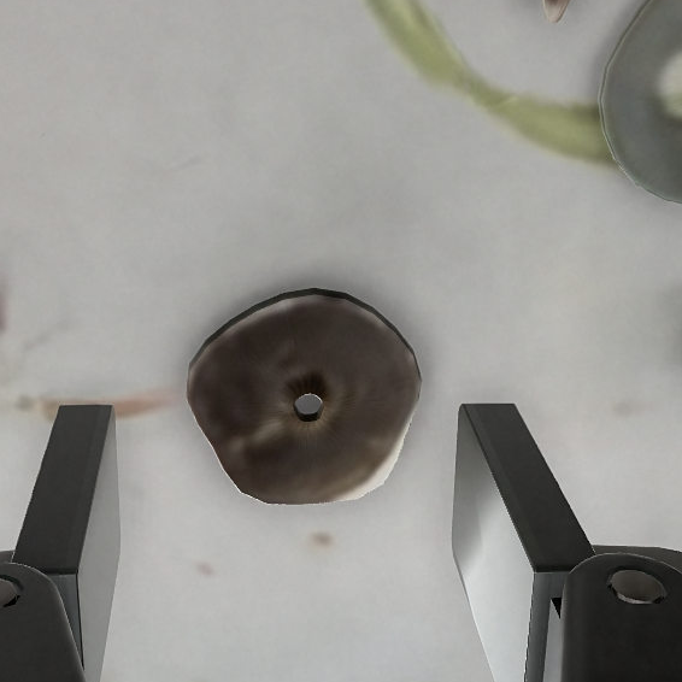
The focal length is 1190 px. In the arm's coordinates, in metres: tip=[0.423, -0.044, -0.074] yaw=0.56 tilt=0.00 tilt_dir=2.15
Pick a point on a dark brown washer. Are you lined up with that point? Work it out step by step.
Dark brown washer: at (360, 359)
Going straight down, the gripper lands at: (280, 406)
Error right in the image ≈ 0.011 m
Error up in the image ≈ 0.007 m
Image right, in the arm's axes = (cos(yaw), sin(yaw)) = (cos(0.56), sin(0.56)) = (0.847, 0.531)
Image up, in the arm's axes = (-sin(yaw), cos(yaw)) = (-0.531, 0.847)
Move = error right × image right + error up × image up = 0.011 × (0.847, 0.531) + 0.007 × (-0.531, 0.847) = (0.006, 0.012) m
Goal = tip + move = (0.423, -0.044) + (0.006, 0.012) = (0.429, -0.032) m
Distance to move = √(0.006² + 0.012²) = 0.013 m
Lined up (within 0.02 m)? 0.013 < 0.02, so yes
